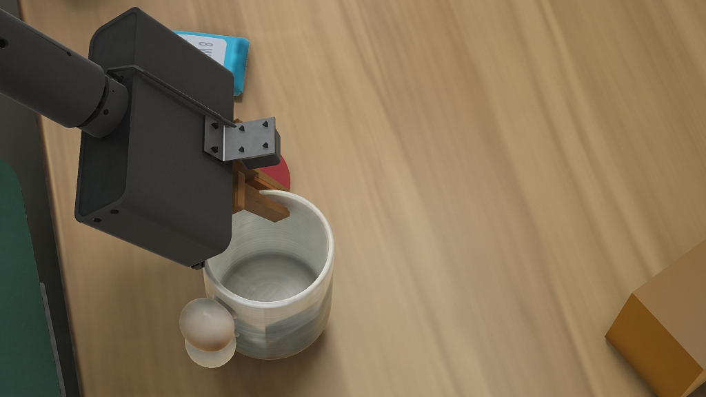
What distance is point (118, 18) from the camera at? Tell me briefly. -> Somewhere near 29.8 inches.
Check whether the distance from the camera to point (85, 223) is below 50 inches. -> Yes
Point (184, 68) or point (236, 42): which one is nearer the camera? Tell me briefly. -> I'd say point (184, 68).
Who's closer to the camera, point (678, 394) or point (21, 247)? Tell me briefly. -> Point (678, 394) is closest.
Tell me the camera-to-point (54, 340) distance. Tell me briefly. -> Approximately 59.2 inches.
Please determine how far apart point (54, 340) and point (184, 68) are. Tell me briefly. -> 32.8 inches
